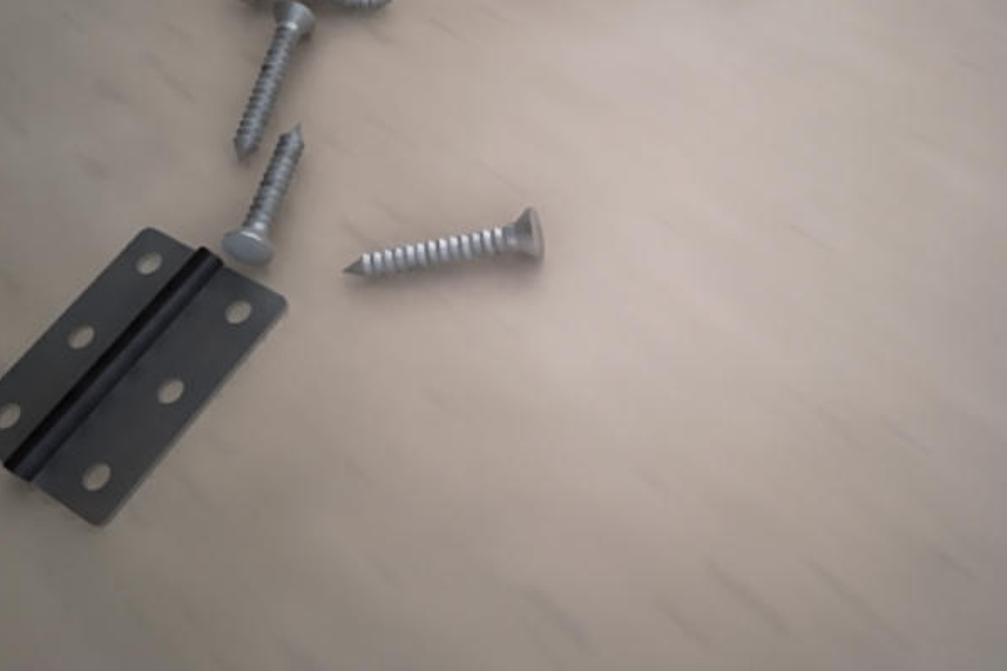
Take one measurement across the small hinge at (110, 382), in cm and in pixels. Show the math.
Actual size ≈ 3.8 cm
Edges: (28, 481), (217, 255)
Size in the image = √((217 - 28)² + (481 - 255)²) = 295 px
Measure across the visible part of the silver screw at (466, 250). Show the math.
Actual size ≈ 2.6 cm
Edges: (367, 278), (542, 230)
Size in the image = √((542 - 367)² + (278 - 230)²) = 181 px
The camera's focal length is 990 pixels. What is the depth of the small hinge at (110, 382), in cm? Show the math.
Depth = focal length · actual size / size in the image = 990 · 3.8 / 295 = 12.8 cm
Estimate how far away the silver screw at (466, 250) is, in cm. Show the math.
Depth = focal length · actual size / size in the image = 990 · 2.6 / 181 = 14.2 cm
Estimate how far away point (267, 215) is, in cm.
14.5
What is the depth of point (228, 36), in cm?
17.2
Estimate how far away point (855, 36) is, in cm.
15.5
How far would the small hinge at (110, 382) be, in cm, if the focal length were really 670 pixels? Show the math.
Depth = focal length · actual size / size in the image = 670 · 3.8 / 295 = 8.6 cm
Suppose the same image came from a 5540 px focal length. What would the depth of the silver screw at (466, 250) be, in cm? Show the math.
Depth = focal length · actual size / size in the image = 5540 · 2.6 / 181 = 79.6 cm
